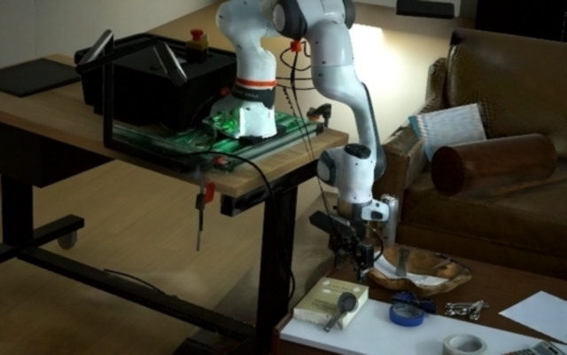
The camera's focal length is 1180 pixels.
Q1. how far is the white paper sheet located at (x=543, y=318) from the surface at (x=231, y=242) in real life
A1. around 5.4 ft

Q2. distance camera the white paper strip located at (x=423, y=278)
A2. around 11.1 ft

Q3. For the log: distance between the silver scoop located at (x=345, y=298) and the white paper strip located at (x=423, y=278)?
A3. around 1.2 ft

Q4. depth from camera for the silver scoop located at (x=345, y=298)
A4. around 10.2 ft

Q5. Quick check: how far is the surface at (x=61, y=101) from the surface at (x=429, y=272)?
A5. around 4.1 ft

